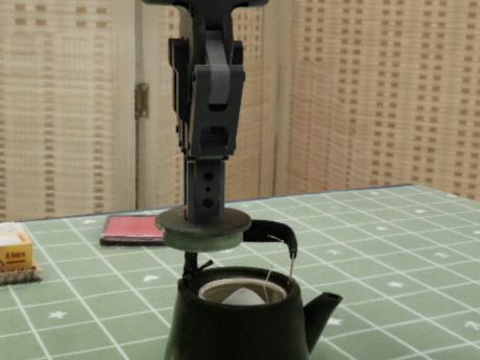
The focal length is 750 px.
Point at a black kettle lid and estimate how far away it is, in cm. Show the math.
Pixel: (178, 236)
Endpoints: (156, 228), (246, 230)
Apparent size = sqrt((246 - 156)**2 + (230 - 228)**2) = 90 px
True size ~ 5.3 cm
Distance = focal length * true size / apparent size = 750 * 5.3 / 90 = 44.2 cm
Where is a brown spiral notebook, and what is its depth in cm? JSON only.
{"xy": [32, 274], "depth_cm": 63.9}
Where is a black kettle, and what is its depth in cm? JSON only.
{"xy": [214, 340], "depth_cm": 44.3}
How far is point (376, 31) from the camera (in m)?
1.265
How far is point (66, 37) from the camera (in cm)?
91.7
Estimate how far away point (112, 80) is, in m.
0.932
